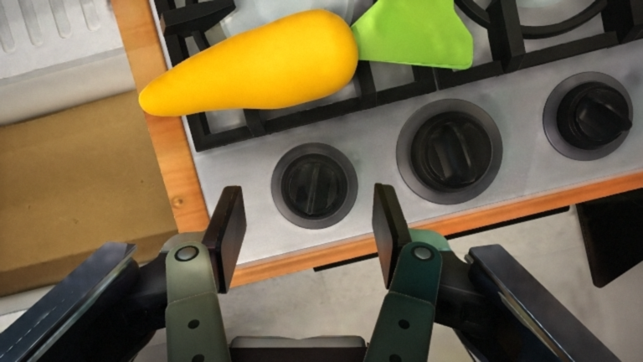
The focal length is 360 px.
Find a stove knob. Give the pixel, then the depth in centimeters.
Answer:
(316,173), 19.0 centimeters

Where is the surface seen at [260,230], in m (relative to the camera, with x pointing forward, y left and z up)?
(0.215, 0.036, -0.029)

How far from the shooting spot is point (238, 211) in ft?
0.457

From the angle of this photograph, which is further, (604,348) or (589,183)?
(589,183)

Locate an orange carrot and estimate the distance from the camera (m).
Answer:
(294, 75), 0.164 m

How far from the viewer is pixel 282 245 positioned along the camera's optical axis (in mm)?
216

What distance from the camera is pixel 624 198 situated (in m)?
0.774

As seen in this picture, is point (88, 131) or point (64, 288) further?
point (88, 131)

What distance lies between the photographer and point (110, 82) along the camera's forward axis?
0.959 ft

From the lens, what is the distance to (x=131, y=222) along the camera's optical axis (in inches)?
12.46

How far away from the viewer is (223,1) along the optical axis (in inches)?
7.34

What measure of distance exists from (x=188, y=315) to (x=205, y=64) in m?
0.116

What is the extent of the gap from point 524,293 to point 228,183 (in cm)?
16.5

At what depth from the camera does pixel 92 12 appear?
0.222 metres

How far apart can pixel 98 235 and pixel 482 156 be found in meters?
0.314

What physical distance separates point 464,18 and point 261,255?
179 mm

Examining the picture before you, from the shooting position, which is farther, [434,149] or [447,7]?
[434,149]

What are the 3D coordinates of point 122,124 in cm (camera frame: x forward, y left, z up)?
(32.2, 17.7, 5.0)

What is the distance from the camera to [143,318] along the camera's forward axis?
105mm
